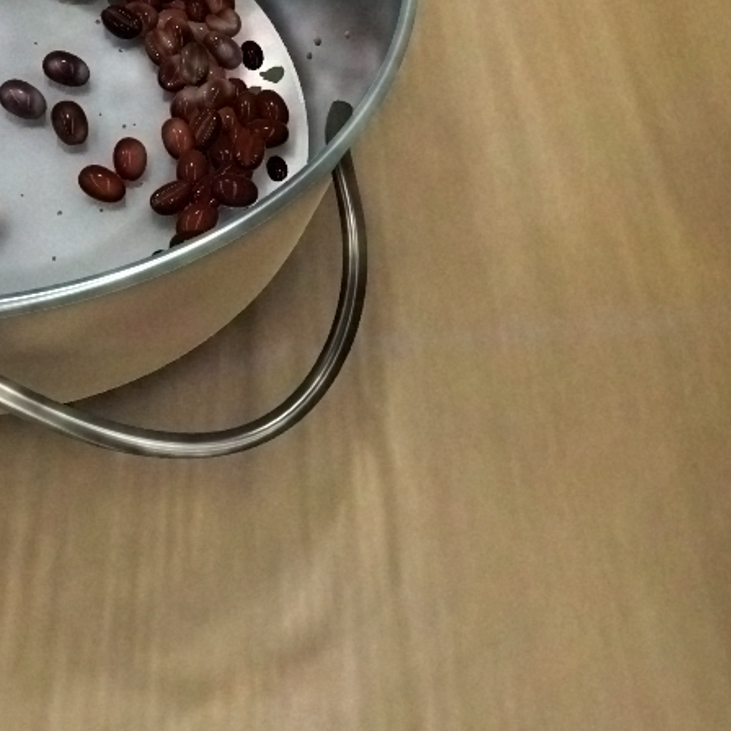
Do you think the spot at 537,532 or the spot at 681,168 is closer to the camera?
the spot at 537,532
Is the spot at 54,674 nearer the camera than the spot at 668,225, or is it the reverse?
the spot at 54,674
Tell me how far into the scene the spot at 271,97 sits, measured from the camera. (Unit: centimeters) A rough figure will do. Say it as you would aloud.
fourteen centimetres
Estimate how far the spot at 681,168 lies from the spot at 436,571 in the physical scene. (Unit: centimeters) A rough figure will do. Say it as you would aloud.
eleven centimetres
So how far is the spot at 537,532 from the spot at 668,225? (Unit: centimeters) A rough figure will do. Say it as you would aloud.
eight centimetres
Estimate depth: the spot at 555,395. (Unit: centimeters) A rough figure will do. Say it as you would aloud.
fifteen centimetres
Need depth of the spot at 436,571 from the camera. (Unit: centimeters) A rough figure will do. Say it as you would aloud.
thirteen centimetres
